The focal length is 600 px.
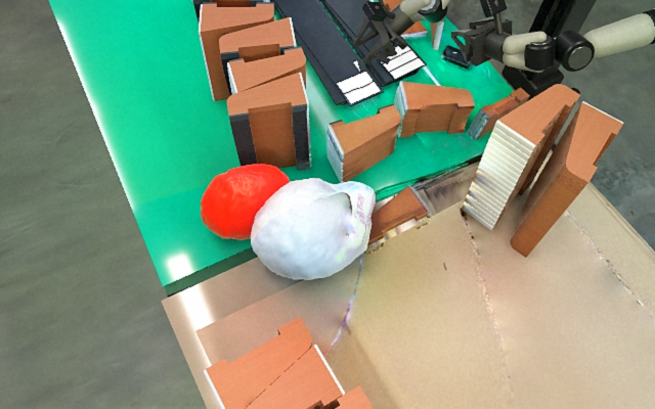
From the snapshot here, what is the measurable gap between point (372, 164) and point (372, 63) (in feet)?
0.942

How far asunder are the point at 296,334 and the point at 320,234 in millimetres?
280

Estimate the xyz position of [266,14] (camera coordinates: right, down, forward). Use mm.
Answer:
(-128, -399, 1269)

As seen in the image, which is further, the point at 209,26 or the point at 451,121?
the point at 451,121

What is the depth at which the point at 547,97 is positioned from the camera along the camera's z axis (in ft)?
3.568

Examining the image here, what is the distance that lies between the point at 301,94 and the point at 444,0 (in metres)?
0.419

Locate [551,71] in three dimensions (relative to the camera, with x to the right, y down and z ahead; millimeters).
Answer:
(741, -442, 2001)

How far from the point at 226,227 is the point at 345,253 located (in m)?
0.243

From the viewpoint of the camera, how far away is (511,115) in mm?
1066

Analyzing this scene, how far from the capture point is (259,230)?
114.4 cm

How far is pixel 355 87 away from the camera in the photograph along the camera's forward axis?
145.8cm

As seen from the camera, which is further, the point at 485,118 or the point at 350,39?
the point at 350,39

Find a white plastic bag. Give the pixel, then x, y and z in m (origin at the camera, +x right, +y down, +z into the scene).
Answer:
(328, 235), at (0.001, 0.058, 1.115)

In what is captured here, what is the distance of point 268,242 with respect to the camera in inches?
44.43

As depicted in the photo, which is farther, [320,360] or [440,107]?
[440,107]

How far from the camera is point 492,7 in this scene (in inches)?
46.70

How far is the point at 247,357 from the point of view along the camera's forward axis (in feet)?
2.777

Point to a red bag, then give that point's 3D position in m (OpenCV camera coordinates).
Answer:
(242,192), at (-0.162, -0.022, 1.143)

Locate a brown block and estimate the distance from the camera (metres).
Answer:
(284,37), 1.241 metres

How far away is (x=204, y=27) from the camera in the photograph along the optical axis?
1246 millimetres
